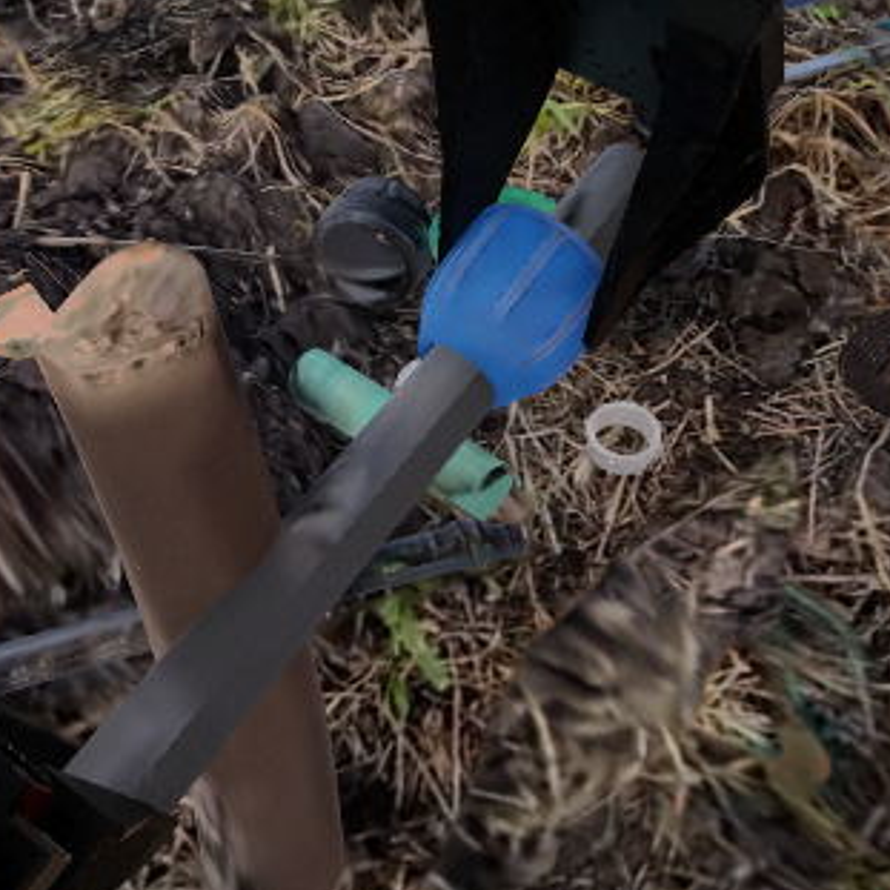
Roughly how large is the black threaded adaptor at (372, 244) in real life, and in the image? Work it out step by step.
True size ≈ 6.3 cm
Opposite edges: (340, 294), (410, 188)
Size in the image = √((410 - 340)² + (294 - 188)²) = 127 px
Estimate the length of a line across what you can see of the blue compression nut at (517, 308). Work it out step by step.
True size ≈ 5.4 cm
Opposite edges: (443, 258), (583, 353)
Size in the image = √((583 - 443)² + (353 - 258)²) = 169 px
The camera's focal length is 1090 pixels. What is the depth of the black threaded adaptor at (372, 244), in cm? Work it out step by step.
Depth = focal length × true size / size in the image = 1090 × 6.3 / 127 = 54.1 cm
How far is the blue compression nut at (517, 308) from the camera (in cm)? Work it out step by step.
Depth = focal length × true size / size in the image = 1090 × 5.4 / 169 = 34.8 cm
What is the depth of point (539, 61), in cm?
34.9
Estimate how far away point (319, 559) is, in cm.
29.7
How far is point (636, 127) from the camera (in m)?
0.63
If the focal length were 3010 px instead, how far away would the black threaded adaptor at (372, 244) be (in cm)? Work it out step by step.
Depth = focal length × true size / size in the image = 3010 × 6.3 / 127 = 149.3 cm
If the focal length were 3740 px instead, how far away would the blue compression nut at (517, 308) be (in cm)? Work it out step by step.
Depth = focal length × true size / size in the image = 3740 × 5.4 / 169 = 119.5 cm
